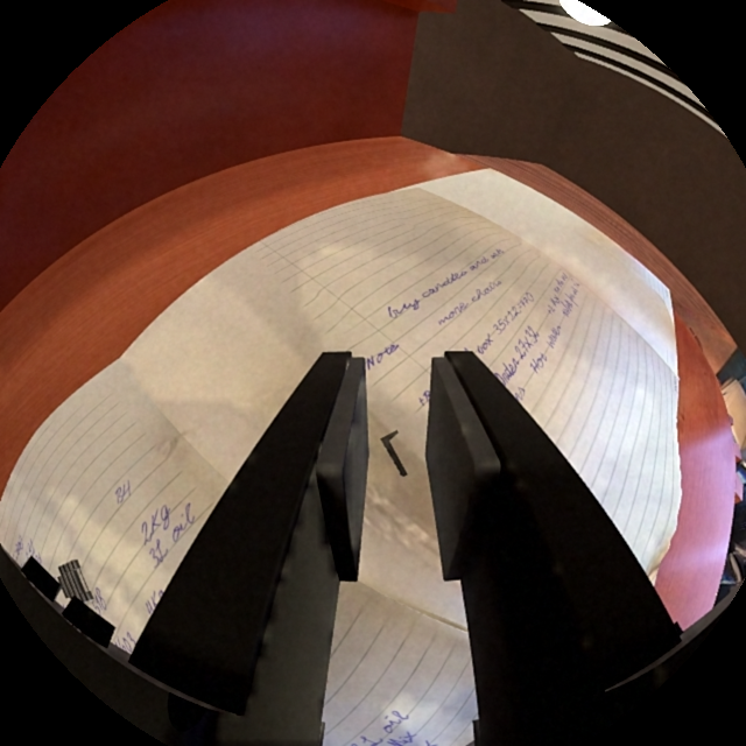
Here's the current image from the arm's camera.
Input: does the gripper's pointing line pass within 4 cm of the spot at x=430, y=219
a: Yes
b: No
Output: b: No
Input: Gripper needs to face the spot at x=584, y=232. What's the shift across and up/down?
a: 19 cm left, then 8 cm down
b: 19 cm left, then 8 cm up
c: 19 cm right, then 8 cm down
d: 19 cm right, then 8 cm up
Output: d: 19 cm right, then 8 cm up
Input: The gripper needs to line up with the spot at x=190, y=387; what side-to-side move does that take?
a: 7 cm left
b: 7 cm right
Output: a: 7 cm left
Input: What is the depth gap between the gripper fingertips and the spot at x=584, y=232, along the approach direction only?
a: 8 cm
b: 19 cm
c: 13 cm
d: 5 cm
Output: b: 19 cm
